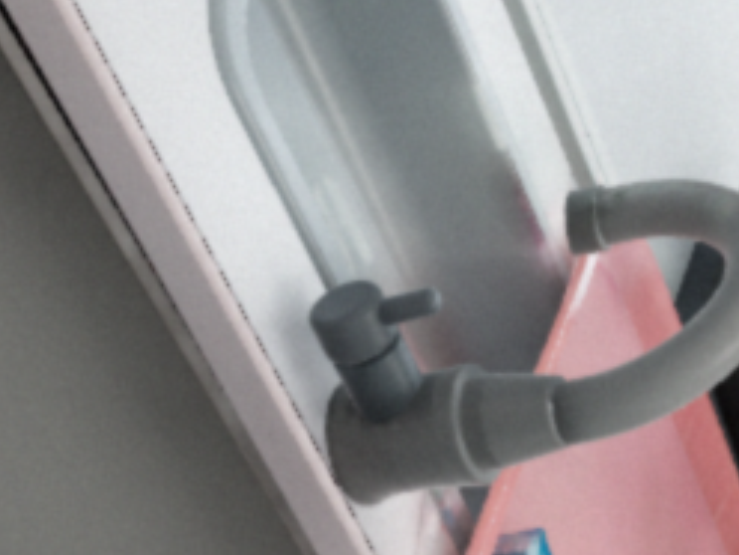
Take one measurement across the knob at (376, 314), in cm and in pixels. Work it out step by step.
True span ≈ 2.3 cm
Endpoints: (360, 280), (391, 343)
Apparent span = √((391 - 360)² + (343 - 280)²) = 70 px
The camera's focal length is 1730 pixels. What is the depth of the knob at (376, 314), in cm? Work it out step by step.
Depth = focal length × true span / apparent span = 1730 × 2.3 / 70 = 56.8 cm
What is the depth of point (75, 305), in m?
0.532
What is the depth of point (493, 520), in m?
0.630
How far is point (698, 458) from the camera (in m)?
0.889
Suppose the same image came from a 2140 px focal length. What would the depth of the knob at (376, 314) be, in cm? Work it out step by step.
Depth = focal length × true span / apparent span = 2140 × 2.3 / 70 = 70.3 cm
